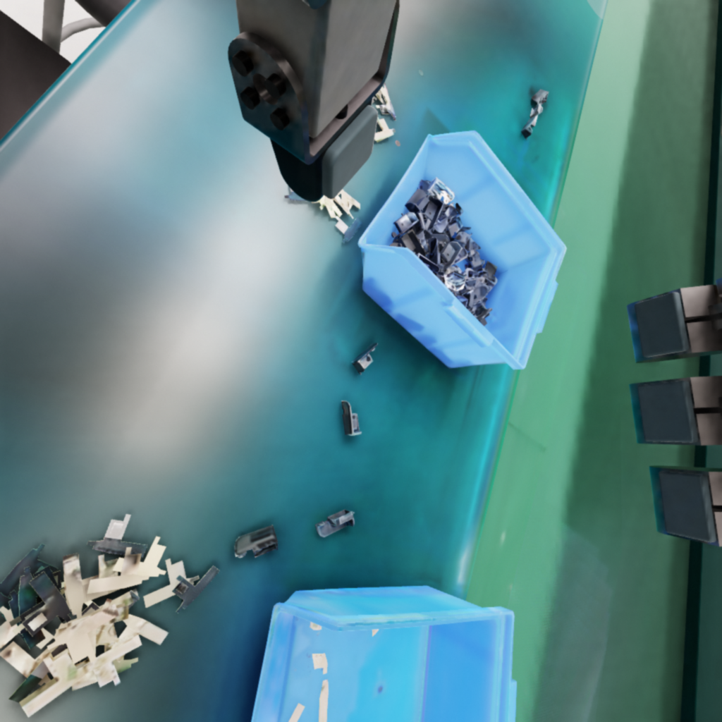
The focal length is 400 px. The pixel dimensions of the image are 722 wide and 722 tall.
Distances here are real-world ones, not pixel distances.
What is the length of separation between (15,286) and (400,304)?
207 mm

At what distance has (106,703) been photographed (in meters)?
0.182

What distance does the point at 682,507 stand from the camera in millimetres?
144

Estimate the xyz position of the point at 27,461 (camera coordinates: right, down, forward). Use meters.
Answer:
(-0.147, 0.044, 0.179)

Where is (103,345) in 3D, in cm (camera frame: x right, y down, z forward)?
(-12.7, -0.8, 20.0)

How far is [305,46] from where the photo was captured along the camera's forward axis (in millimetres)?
72

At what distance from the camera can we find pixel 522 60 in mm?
448

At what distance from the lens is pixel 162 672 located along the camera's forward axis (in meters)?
0.195

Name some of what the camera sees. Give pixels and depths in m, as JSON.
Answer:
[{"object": "pale beige strip", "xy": [110, 672], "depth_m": 0.181}]

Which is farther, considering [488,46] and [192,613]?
[488,46]

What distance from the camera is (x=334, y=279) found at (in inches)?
10.92

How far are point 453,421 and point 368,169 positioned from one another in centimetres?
20.4

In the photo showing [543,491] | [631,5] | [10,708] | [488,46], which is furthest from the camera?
[631,5]

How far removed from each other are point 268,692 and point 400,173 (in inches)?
13.51

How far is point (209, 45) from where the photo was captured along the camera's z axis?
252 millimetres

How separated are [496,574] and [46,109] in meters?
0.429

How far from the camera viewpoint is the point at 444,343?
29.2 centimetres

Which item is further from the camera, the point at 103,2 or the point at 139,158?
the point at 103,2
